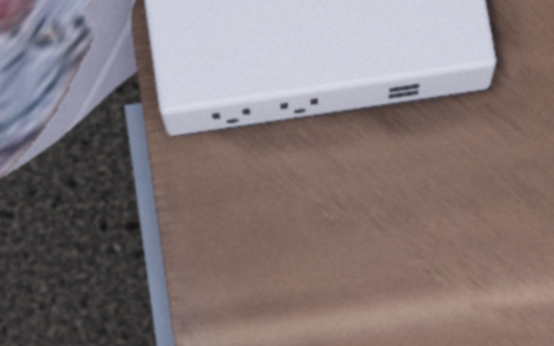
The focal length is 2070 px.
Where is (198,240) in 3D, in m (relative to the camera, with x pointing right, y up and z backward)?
(-0.034, -0.029, -0.890)

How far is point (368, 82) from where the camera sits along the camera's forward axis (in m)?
0.860

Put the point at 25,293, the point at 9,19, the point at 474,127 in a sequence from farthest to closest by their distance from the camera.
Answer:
1. the point at 25,293
2. the point at 474,127
3. the point at 9,19

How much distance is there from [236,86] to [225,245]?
7.3 cm

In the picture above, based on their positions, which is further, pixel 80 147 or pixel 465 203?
pixel 80 147

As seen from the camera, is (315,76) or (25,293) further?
(25,293)

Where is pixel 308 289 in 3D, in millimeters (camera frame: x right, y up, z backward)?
(13, -50, -884)

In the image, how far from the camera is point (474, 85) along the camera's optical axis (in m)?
0.886

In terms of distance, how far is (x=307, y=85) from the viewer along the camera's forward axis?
2.820 ft

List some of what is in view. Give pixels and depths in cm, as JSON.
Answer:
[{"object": "white box", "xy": [344, 45], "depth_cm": 86.3}]

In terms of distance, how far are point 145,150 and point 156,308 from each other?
71 mm

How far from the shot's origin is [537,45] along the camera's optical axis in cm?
90.6

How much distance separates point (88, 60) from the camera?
37.15 inches

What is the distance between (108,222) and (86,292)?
0.063 m

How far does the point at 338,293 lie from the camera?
0.883m

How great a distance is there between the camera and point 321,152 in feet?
2.944

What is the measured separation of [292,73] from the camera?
861mm

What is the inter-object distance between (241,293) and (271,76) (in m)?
0.096
